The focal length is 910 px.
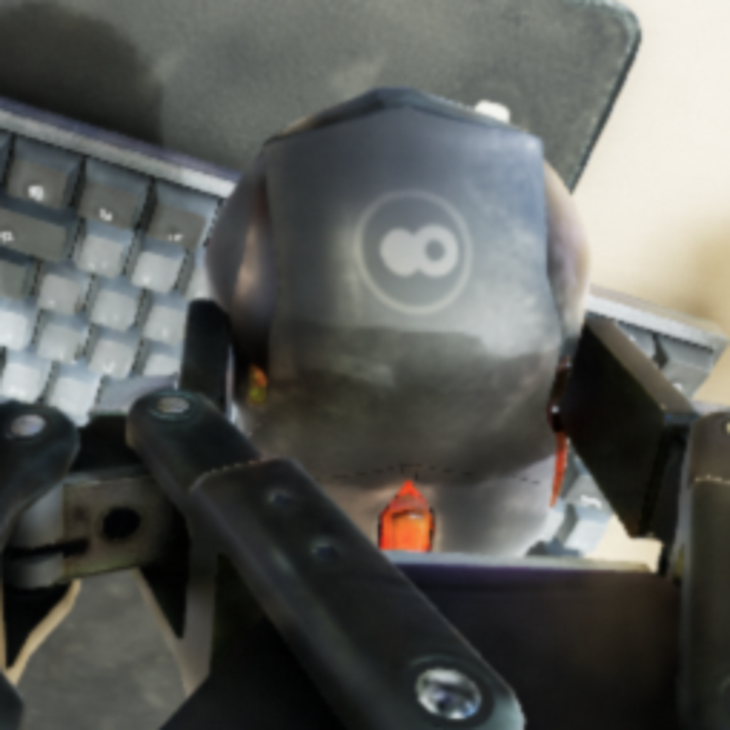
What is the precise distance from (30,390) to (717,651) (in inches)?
10.89

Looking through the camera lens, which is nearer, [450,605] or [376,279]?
[450,605]

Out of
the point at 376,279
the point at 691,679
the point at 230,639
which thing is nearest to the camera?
the point at 691,679

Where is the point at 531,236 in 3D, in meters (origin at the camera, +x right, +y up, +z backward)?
(0.025, 0.021, -0.146)

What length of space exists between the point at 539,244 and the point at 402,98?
3.2cm

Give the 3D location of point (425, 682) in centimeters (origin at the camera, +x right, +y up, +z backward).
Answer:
(0.4, -2.4, -7.6)

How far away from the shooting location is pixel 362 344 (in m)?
0.142

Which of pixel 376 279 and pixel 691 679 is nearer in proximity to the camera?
pixel 691 679

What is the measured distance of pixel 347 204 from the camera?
0.141 m

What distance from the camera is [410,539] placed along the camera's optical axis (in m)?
0.178

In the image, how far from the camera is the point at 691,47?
30.8 centimetres

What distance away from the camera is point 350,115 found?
14.3cm

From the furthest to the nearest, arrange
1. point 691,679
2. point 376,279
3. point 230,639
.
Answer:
point 376,279 → point 230,639 → point 691,679

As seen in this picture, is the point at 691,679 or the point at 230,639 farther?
the point at 230,639

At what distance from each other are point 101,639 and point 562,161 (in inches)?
12.51

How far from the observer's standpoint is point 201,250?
0.308 meters

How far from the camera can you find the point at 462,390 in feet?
0.484

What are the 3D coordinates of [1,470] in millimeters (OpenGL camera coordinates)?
(-42, -12, -102)

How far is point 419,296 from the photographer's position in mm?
141

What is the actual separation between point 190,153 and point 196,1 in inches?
2.09

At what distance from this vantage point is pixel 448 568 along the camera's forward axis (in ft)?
0.335

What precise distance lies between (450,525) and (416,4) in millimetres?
179

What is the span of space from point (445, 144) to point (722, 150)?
0.223 m
